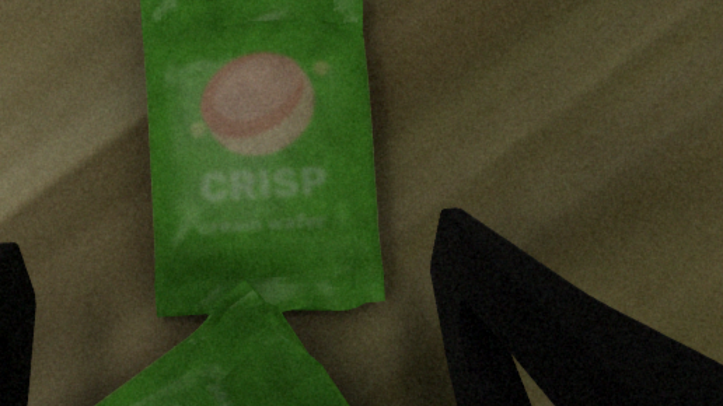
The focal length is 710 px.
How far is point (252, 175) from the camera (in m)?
0.152
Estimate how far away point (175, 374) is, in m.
0.147
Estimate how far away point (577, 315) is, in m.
0.077
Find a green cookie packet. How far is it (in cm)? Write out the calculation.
Position in the image: (227, 128)
Opposite edges: (150, 159), (373, 147)
Span in pixels = √((373 - 150)² + (159 - 147)²) = 223 px
Real span ≈ 4.9 cm
Distance = focal length · real span / span in pixels = 710 · 4.9 / 223 = 15.6 cm
